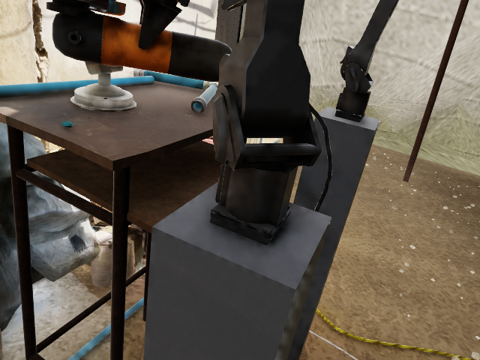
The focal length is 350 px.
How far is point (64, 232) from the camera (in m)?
1.165
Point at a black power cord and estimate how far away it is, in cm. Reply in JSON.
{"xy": [328, 148], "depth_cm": 59.0}
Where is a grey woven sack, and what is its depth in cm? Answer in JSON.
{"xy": [83, 250], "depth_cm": 118.8}
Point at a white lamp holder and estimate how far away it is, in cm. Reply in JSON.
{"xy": [118, 100], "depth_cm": 61.5}
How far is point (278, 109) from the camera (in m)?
0.307
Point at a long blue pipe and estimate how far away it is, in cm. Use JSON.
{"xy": [10, 90], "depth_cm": 58.1}
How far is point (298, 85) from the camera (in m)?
0.312
